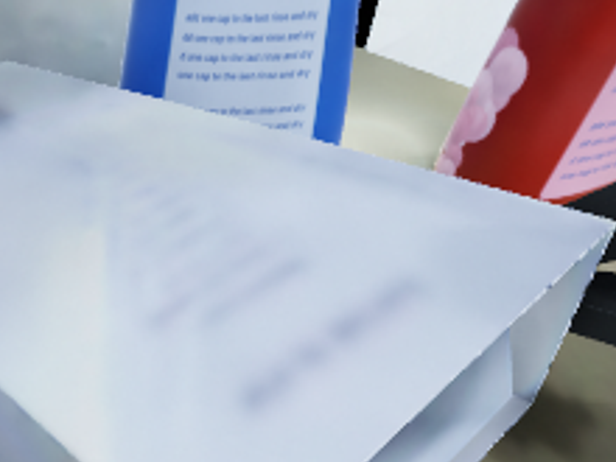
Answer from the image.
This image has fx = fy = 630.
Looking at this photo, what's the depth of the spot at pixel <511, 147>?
around 11 inches
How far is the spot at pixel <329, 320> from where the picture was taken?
around 5 inches
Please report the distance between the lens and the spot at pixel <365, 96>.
around 15 inches
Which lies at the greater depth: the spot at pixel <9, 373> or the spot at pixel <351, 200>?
the spot at pixel <351, 200>
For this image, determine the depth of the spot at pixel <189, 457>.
around 4 inches
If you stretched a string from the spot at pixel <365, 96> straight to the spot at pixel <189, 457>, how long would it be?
around 13 inches
